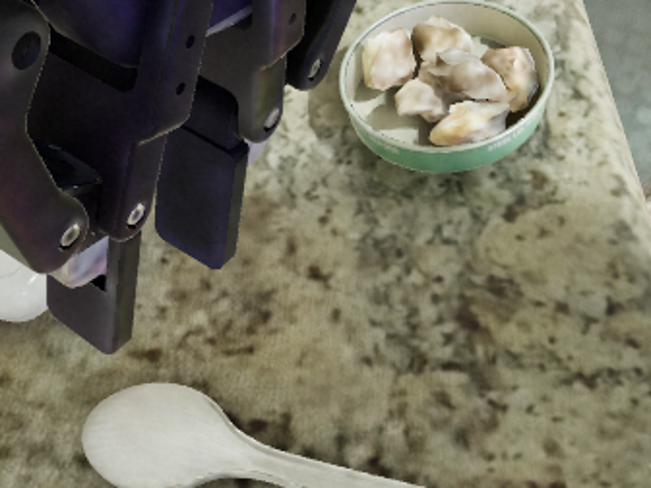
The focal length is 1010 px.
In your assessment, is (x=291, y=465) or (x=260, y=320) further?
(x=260, y=320)

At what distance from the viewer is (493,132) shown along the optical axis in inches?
13.80

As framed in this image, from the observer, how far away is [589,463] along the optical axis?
29.0 cm

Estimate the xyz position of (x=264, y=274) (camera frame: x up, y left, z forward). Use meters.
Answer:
(-0.010, 0.021, 0.342)

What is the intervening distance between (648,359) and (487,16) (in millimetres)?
145

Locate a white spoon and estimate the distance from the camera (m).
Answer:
[175, 438], 0.295 m

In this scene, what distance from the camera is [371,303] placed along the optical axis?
0.330 meters

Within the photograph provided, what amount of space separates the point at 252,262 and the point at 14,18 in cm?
21.1

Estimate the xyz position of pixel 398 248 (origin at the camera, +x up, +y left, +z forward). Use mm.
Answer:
(-2, -24, 341)

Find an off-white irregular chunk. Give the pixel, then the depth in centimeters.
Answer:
(390, 49), 36.6 centimeters

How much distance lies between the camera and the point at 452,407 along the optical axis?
305mm

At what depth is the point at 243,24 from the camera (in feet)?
0.663

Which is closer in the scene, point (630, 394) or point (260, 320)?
point (630, 394)

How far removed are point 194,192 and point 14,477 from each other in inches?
5.05

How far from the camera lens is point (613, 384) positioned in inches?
11.94

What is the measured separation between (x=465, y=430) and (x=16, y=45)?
196mm

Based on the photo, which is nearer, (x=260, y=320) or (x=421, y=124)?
(x=260, y=320)

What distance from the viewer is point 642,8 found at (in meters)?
0.835

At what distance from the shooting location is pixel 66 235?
0.176 meters
